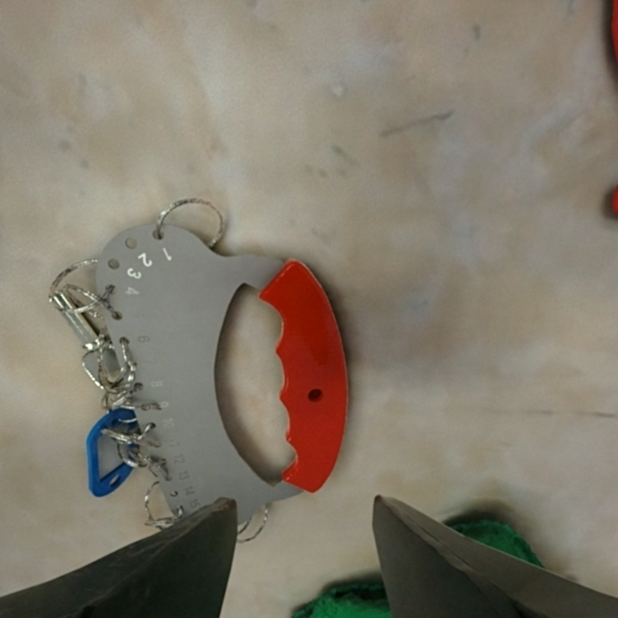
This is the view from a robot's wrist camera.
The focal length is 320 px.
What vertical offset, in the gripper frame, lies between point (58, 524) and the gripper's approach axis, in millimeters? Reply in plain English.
Should be 95mm down.
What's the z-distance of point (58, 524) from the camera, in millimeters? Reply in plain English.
Maybe 181mm.
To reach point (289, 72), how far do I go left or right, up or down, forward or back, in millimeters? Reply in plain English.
6mm to the left, 119mm up and 57mm forward, gripper frame.
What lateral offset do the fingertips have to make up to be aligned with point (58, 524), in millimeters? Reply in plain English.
Estimate: 142mm to the left.
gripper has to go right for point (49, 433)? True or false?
False
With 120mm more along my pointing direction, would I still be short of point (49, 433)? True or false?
False
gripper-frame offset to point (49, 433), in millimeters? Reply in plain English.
The TCP reaches point (49, 433) after a tool-frame translation of 127mm to the left, 29mm down and 55mm forward.
